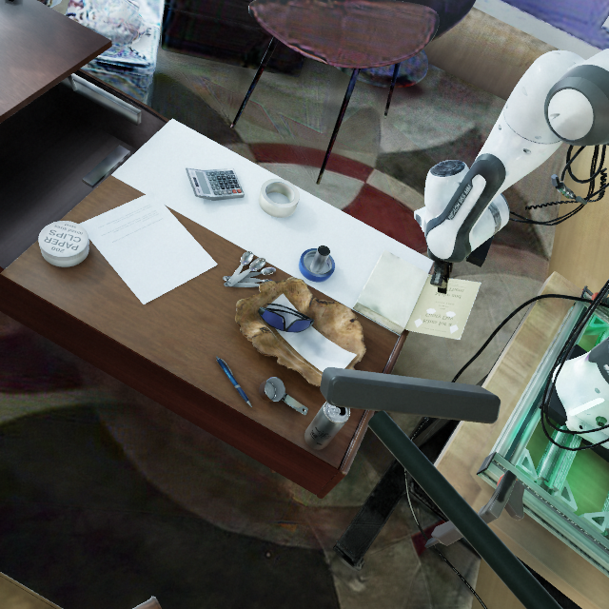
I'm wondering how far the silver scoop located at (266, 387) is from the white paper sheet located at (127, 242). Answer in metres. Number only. 0.50
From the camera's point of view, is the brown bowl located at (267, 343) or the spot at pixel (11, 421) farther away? spot at pixel (11, 421)
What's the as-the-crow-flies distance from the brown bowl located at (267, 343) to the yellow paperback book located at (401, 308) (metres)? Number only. 0.37
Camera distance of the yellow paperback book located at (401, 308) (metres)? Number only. 1.49
